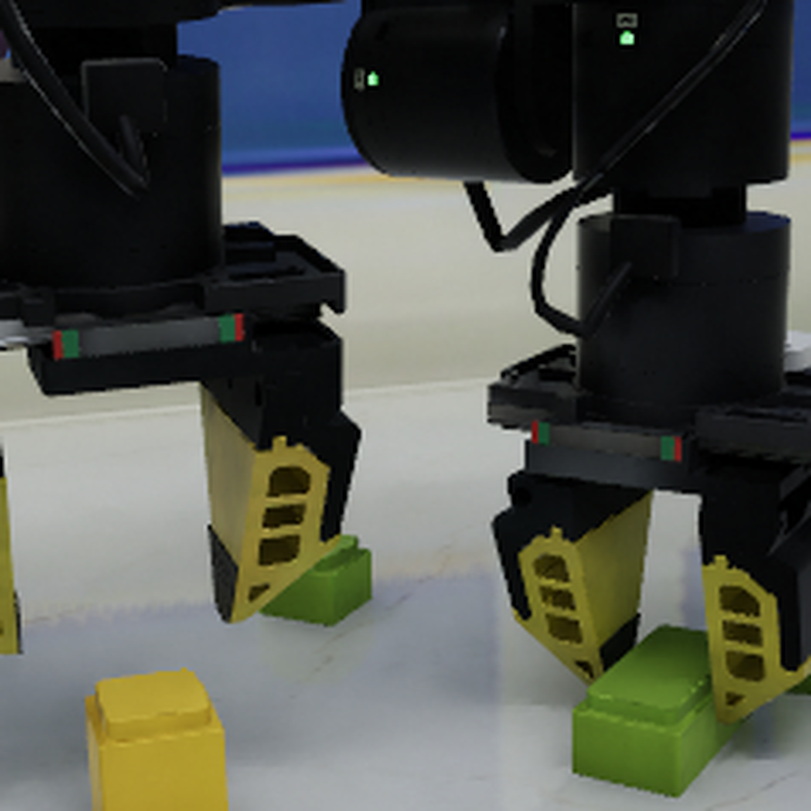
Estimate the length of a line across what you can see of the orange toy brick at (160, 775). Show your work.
True size ≈ 3.3 cm
Edge pixels: (92, 781), (224, 771)
Apparent size = √((224 − 92)² + (781 − 771)²) = 132 px
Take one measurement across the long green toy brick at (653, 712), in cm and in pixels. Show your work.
True size ≈ 3.6 cm
Edge pixels: (607, 672), (708, 760)
Apparent size = √((708 − 607)² + (760 − 672)²) = 134 px
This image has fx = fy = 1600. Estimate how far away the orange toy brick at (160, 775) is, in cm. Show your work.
Distance = focal length × true size / apparent size = 1600 × 3.3 / 132 = 40.0 cm
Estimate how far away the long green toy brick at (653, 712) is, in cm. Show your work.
Distance = focal length × true size / apparent size = 1600 × 3.6 / 134 = 43.0 cm
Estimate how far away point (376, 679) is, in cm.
52.1
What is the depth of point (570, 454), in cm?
43.3
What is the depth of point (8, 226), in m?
0.355
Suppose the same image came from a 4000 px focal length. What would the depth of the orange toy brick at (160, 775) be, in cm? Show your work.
Distance = focal length × true size / apparent size = 4000 × 3.3 / 132 = 100.0 cm
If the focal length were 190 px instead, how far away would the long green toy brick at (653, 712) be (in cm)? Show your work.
Distance = focal length × true size / apparent size = 190 × 3.6 / 134 = 5.1 cm
